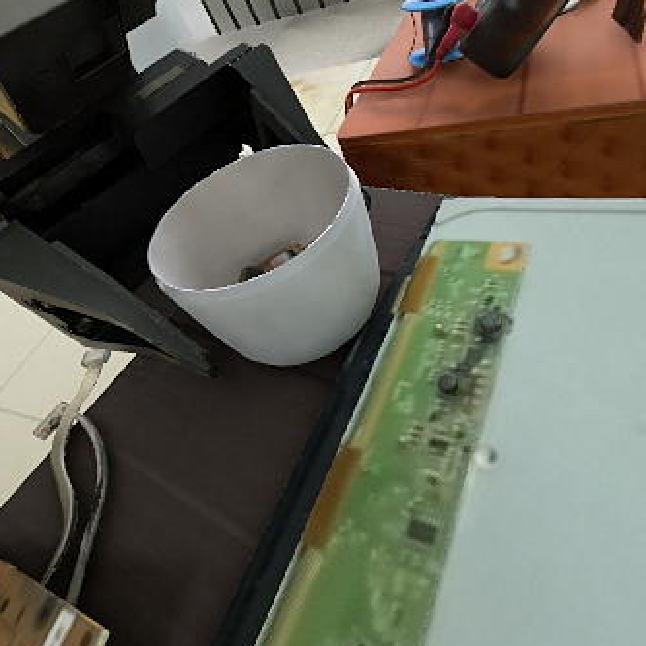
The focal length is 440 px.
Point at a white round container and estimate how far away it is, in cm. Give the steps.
Pixel: (189, 262)
Edge pixels: (232, 161), (300, 364)
Span in pixels = sqrt((300 - 232)^2 + (364 - 161)^2) = 214 px
True span: about 9.0 cm
Depth = focal length * true span / span in pixels = 440 * 9.0 / 214 = 18.5 cm
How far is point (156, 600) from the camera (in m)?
0.140
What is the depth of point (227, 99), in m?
0.195
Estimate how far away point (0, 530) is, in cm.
17.2
